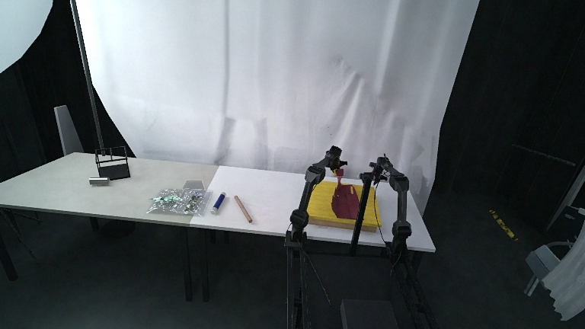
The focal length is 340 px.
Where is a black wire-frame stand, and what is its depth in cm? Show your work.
Location: (123, 170)
Opposite edges: (109, 147), (114, 179)
Apparent span = √((114 - 109)² + (179 - 147)²) = 32 px
Real span ≈ 24.7 cm
Distance = focal length · real span / apparent span = 340 · 24.7 / 32 = 262.4 cm
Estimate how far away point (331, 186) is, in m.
2.447
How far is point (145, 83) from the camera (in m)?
2.561
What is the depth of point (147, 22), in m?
2.354
